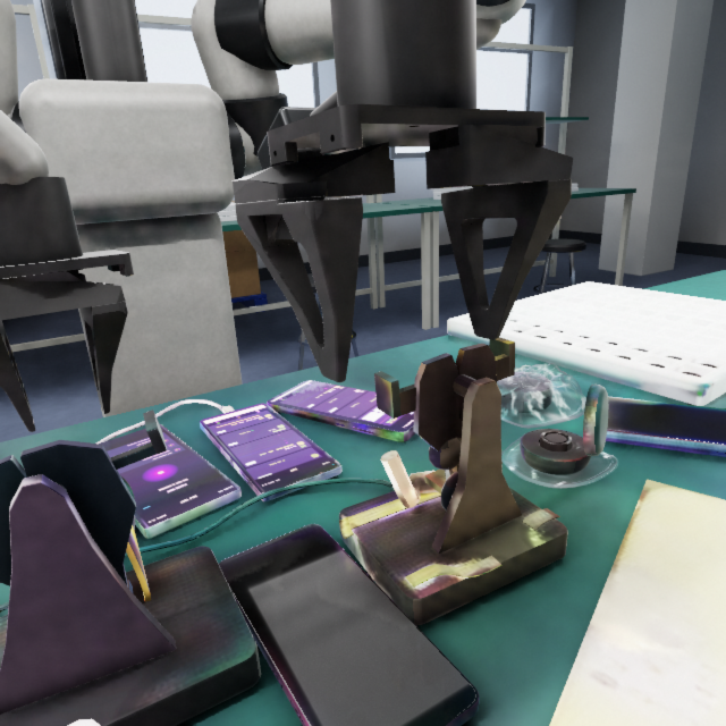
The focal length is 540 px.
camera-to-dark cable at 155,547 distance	35.0 cm
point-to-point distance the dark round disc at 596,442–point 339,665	24.3 cm
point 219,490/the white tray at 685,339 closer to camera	point 219,490
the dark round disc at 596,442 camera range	39.6 cm
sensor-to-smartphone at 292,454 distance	45.6 cm
